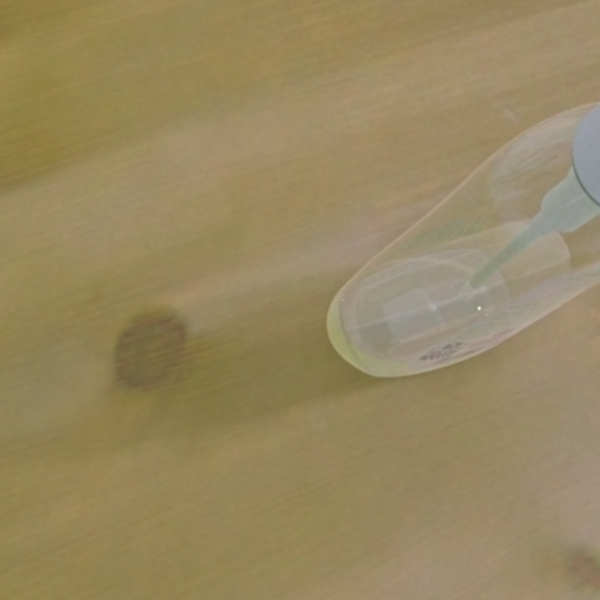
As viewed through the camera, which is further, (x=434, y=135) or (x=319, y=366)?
(x=434, y=135)

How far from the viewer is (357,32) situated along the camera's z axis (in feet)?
1.433

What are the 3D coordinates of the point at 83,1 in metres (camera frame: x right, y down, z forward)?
(-0.068, -0.094, 0.415)

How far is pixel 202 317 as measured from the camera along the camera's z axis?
1.305 feet

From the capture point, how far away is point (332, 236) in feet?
1.363

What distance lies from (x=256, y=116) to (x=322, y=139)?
0.022 m

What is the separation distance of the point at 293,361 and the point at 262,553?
0.058 metres

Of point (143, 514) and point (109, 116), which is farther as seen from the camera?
point (109, 116)

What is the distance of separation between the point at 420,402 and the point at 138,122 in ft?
0.401

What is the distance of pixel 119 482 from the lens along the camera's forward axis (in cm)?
37.9

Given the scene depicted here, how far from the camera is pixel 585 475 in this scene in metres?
0.416

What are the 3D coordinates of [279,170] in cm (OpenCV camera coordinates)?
(-0.6, -4.1, 41.7)

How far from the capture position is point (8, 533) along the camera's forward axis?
367mm

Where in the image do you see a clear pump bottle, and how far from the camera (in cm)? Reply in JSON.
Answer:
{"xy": [555, 231], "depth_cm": 29.6}

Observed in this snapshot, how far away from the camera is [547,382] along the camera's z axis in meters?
0.421

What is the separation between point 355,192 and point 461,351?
6.7 cm

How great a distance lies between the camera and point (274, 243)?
16.14 inches
